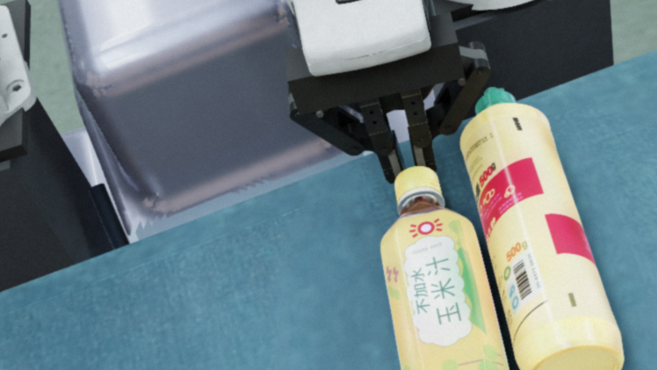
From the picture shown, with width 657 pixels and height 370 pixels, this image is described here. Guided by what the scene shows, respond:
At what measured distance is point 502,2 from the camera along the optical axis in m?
0.837

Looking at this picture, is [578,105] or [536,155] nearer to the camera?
[536,155]

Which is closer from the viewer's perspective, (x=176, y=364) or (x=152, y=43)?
(x=176, y=364)

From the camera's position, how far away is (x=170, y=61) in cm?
88.8

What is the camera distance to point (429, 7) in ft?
1.989

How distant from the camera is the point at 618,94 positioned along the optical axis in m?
0.759

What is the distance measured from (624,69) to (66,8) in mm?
484

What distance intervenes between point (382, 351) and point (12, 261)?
0.418 metres

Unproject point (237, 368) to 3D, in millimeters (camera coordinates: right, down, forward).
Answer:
(-58, 117, 684)

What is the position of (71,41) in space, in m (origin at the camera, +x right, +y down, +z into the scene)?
(-0.220, -0.123, 0.915)

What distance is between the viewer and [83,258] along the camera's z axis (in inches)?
38.91

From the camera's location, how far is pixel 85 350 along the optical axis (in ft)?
2.370

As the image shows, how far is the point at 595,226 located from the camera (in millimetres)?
690

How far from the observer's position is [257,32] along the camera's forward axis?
35.15 inches

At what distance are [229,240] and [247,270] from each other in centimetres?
3.2

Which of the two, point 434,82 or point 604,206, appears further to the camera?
point 604,206

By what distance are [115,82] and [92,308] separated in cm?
22.1
